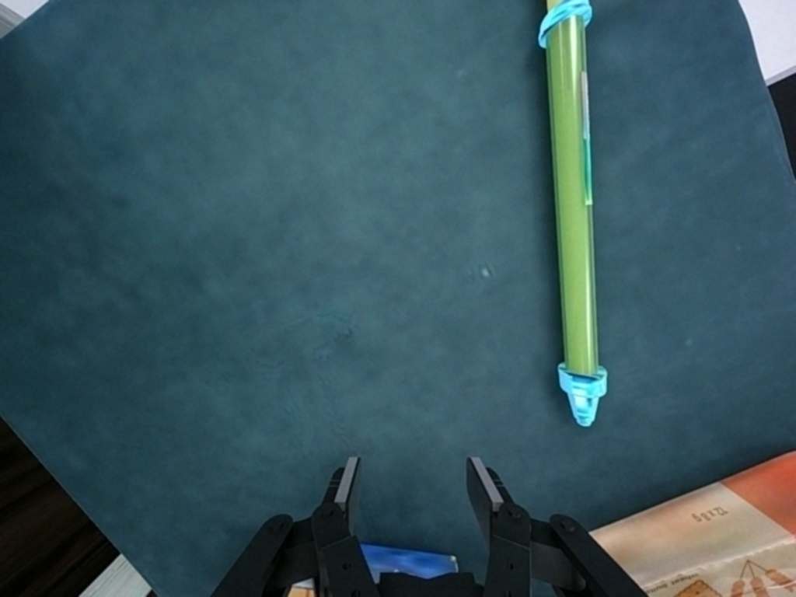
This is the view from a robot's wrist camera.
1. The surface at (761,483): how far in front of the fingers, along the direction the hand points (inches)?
Approximately 2.9 in
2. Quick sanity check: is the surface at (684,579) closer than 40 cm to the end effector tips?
Yes
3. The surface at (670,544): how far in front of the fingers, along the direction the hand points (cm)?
Approximately 7.0 cm
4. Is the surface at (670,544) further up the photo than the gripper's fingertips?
No
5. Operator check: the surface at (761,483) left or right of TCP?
Right
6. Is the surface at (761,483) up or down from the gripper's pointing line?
Down
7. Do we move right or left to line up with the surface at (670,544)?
Right
